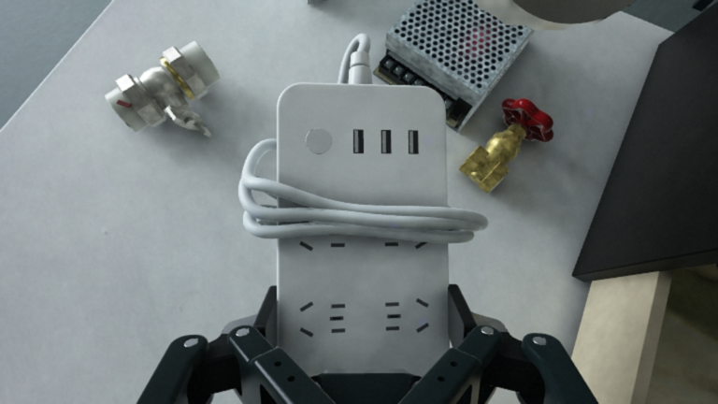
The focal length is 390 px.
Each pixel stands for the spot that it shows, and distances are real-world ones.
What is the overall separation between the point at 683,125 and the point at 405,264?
25.5 centimetres

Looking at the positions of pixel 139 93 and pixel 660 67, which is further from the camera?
pixel 660 67

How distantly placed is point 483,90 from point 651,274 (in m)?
0.179

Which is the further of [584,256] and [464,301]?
[584,256]

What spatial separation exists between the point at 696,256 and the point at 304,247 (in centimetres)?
20.9

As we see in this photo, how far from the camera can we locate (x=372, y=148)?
0.629ft

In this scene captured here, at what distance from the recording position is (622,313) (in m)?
0.260

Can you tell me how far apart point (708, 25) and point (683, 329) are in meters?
0.252

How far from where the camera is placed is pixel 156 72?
318 mm

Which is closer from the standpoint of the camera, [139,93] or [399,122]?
[399,122]

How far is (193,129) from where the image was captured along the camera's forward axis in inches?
13.42

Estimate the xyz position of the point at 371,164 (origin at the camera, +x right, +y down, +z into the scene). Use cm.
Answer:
(0.6, -1.9, 19.1)

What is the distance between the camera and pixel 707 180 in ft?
0.764

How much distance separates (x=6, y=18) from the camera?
4.110 ft

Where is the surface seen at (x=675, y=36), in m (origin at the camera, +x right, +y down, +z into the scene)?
(0.300, -0.157, 0.369)

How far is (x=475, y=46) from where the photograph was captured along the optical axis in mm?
337

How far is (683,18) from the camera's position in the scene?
1.330 m

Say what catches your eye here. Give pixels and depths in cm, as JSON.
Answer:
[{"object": "silver metal pipe fitting", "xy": [192, 71], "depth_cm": 32.1}, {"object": "brass valve", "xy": [489, 165], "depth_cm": 32.0}, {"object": "white power strip", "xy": [362, 301], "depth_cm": 18.8}]
